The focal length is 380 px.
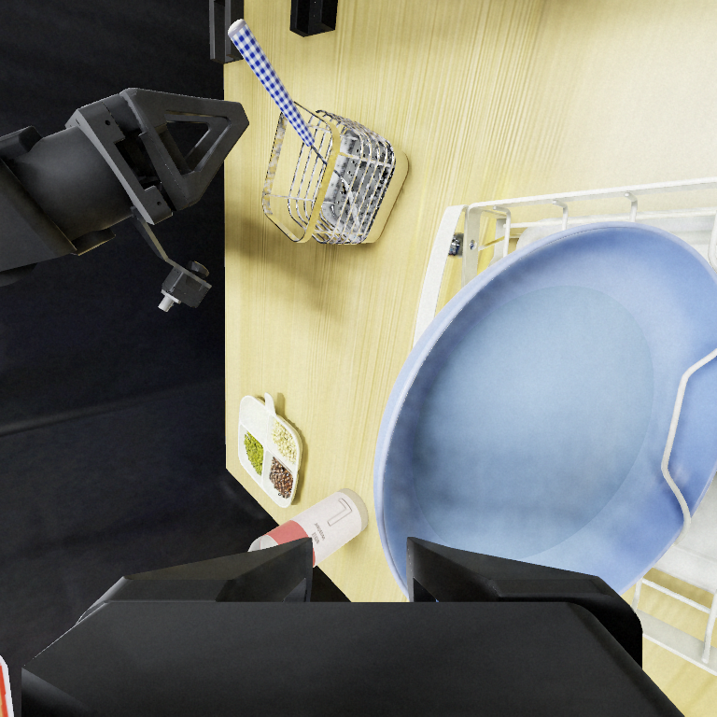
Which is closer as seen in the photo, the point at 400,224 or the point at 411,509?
the point at 411,509

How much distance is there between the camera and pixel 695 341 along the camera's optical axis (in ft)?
0.696

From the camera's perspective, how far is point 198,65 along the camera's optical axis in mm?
1103

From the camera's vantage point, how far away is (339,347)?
0.491 metres

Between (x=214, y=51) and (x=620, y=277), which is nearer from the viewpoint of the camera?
(x=620, y=277)

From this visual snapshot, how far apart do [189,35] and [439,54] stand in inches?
43.82

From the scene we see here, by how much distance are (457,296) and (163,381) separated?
126.4 cm

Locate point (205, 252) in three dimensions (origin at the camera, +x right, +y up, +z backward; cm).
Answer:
(-50.6, 35.2, -126.0)

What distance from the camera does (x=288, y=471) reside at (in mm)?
616

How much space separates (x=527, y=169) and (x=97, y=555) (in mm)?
873

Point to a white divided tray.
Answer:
(250, 414)

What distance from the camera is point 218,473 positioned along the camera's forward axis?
90.9cm

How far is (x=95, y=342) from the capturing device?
3.569ft

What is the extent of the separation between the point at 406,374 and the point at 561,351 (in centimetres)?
10.1

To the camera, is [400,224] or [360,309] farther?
[360,309]

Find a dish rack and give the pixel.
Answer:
[433,279]

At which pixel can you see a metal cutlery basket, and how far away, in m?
(363, 159), 0.323 m

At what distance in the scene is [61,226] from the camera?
0.230m

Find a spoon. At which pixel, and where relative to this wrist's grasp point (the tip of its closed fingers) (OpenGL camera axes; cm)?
(292,113), offset (-5.4, 26.5, -18.3)

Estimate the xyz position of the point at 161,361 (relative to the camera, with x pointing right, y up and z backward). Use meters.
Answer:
(-0.637, -0.011, -1.226)

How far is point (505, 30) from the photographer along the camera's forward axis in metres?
0.289
